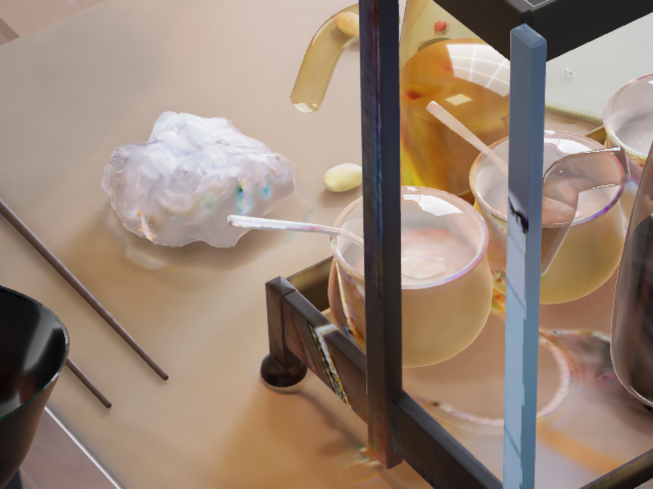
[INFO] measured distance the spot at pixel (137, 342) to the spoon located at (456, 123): 0.21 metres
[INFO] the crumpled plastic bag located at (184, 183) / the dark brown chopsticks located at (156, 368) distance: 0.12 metres
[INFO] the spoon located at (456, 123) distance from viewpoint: 1.54 metres
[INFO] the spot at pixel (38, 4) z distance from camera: 2.96 metres
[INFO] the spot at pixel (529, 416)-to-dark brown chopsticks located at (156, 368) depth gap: 0.24 metres
